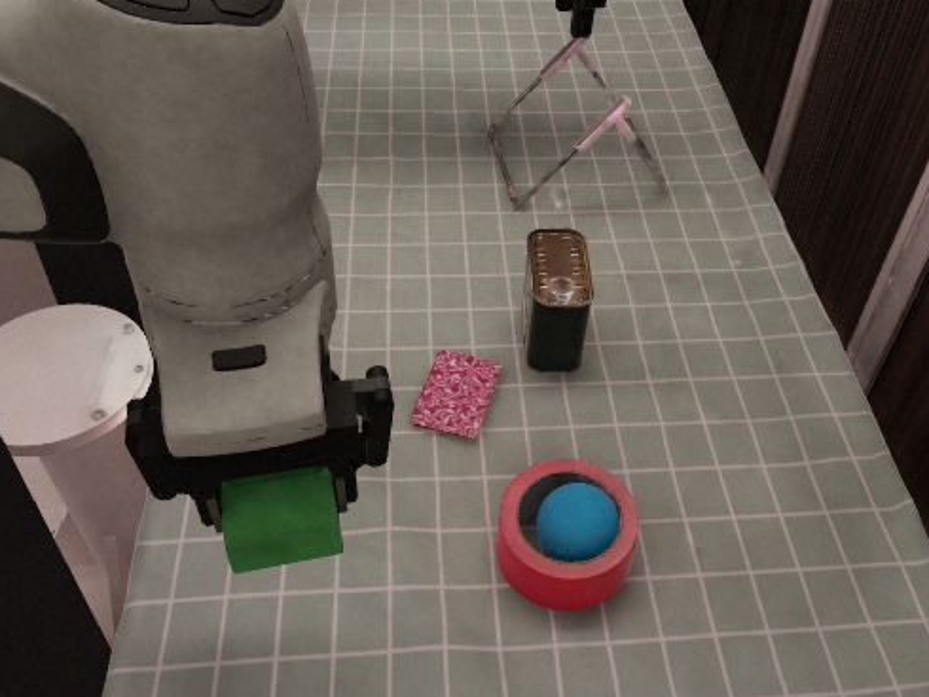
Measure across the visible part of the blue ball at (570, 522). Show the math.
Real size ≈ 5.9 cm
Edges: (536, 522), (619, 522)
Apparent size = 619 − 536 = 83 px
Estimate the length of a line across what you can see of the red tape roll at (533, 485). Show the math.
Real size ≈ 11.0 cm
Edges: (552, 609), (580, 460)
Apparent size = √((580 − 552)² + (609 − 460)²) = 152 px
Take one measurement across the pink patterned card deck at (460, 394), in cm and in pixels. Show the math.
Real size ≈ 5.6 cm
Edges: (426, 382), (487, 404)
Apparent size = √((487 − 426)² + (404 − 382)²) = 65 px
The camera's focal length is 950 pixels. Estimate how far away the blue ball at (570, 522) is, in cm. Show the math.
Distance from the camera = focal length × real size / apparent size = 950 × 5.9 / 83 = 67.5 cm
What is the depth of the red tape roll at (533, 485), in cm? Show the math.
Distance from the camera = focal length × real size / apparent size = 950 × 11.0 / 152 = 68.8 cm
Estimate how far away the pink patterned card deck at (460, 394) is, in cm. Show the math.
Distance from the camera = focal length × real size / apparent size = 950 × 5.6 / 65 = 81.8 cm
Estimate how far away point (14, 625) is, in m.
0.84
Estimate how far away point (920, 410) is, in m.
1.05
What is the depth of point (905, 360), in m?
1.06
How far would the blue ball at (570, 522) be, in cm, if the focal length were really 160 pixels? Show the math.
Distance from the camera = focal length × real size / apparent size = 160 × 5.9 / 83 = 11.4 cm
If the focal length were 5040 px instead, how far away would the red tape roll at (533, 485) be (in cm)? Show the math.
Distance from the camera = focal length × real size / apparent size = 5040 × 11.0 / 152 = 364.7 cm
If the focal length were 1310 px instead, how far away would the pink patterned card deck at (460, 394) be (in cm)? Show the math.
Distance from the camera = focal length × real size / apparent size = 1310 × 5.6 / 65 = 112.9 cm
